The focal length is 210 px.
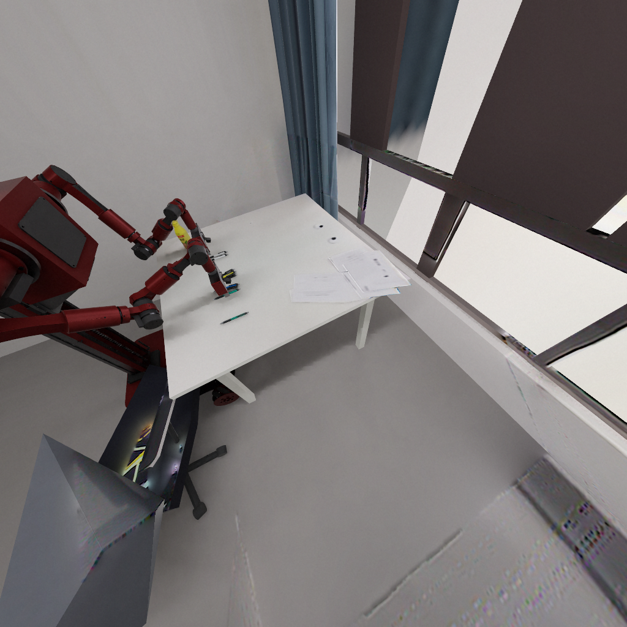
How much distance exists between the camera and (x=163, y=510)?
873 mm

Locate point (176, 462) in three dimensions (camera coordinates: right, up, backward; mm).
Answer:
(-637, -691, -971)

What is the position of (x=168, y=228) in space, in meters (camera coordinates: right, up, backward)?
(-0.756, 0.442, -1.092)

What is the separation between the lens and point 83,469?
28.73 inches

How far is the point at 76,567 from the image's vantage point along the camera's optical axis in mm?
585

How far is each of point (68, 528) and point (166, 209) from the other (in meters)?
1.170

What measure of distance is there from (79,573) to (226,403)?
2.980 feet

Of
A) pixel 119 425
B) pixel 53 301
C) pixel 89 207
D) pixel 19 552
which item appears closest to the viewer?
pixel 19 552

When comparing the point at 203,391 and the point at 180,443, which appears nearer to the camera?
the point at 180,443

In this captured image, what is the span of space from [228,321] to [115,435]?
2.730ft

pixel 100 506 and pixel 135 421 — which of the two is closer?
pixel 100 506

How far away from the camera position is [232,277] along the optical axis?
3.967 ft

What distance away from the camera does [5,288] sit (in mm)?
572

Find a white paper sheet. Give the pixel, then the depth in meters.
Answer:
(325,290), 1.085 meters

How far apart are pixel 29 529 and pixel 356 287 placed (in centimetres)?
133.7

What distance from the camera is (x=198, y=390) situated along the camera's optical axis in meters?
1.215

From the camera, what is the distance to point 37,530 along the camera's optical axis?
1.918ft

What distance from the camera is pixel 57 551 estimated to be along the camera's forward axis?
583 millimetres
